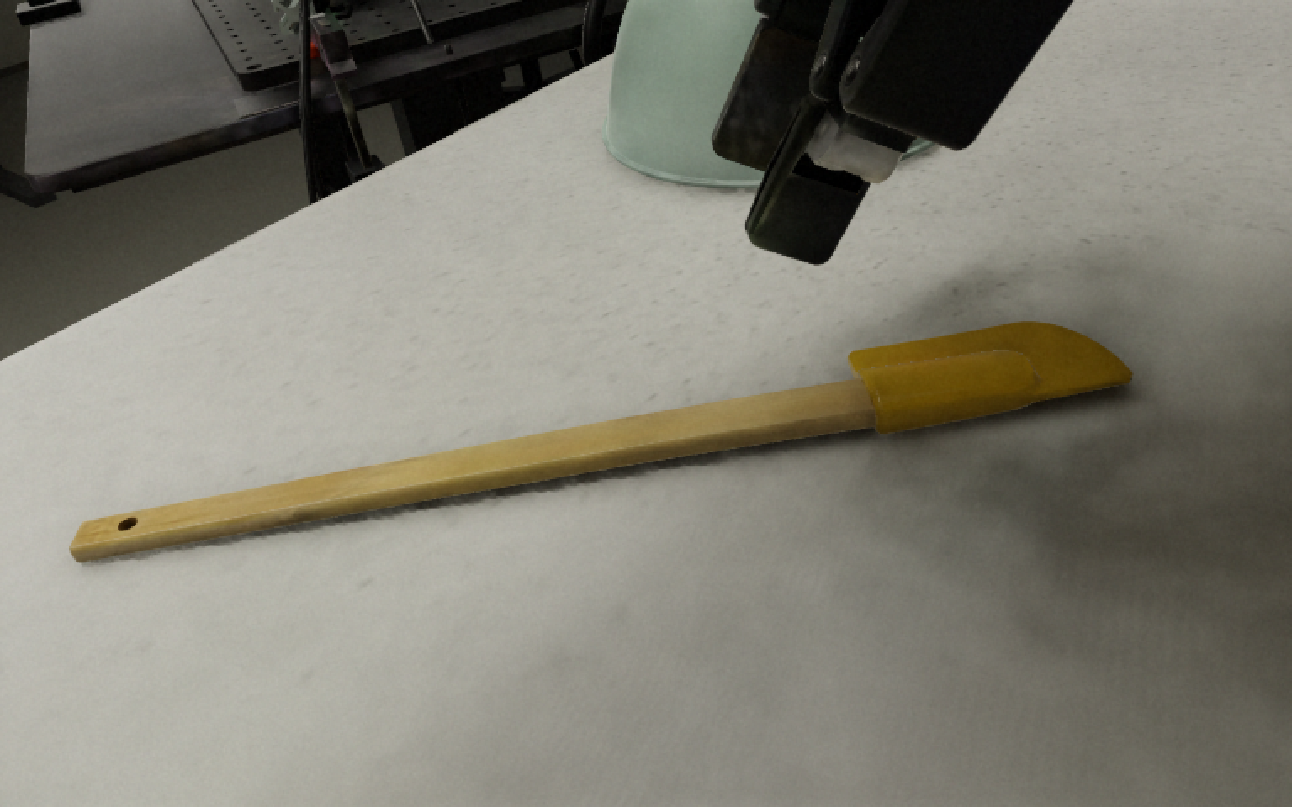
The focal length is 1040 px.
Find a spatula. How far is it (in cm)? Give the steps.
Location: (899, 402)
Endpoints: (77, 530), (1108, 350)
Size in the image = √((1108 − 77)² + (530 − 350)²) = 1047 px
Real size ≈ 28.8 cm
Depth = focal length × real size ÷ size in the image = 1040 × 28.8 ÷ 1047 = 28.6 cm
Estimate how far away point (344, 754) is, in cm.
22.0
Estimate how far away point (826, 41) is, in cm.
21.6
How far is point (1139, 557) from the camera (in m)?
0.233
